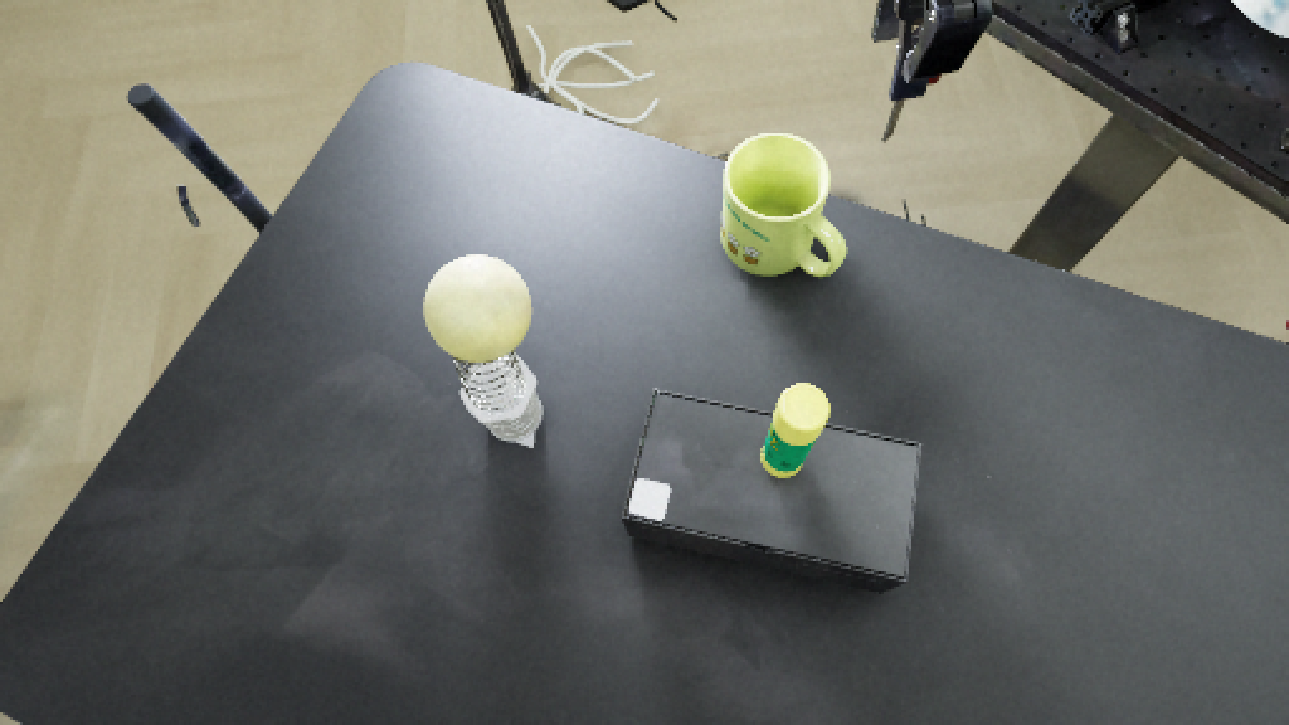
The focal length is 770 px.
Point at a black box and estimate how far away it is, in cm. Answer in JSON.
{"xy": [877, 477], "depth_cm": 55.2}
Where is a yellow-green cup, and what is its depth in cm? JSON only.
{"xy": [796, 185], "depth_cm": 68.8}
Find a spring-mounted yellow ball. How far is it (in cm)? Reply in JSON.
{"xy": [479, 303], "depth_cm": 50.0}
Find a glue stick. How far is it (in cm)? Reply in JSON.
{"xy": [789, 464], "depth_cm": 52.1}
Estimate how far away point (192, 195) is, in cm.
167.1
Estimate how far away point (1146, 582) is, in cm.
58.7
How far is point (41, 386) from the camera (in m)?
1.516
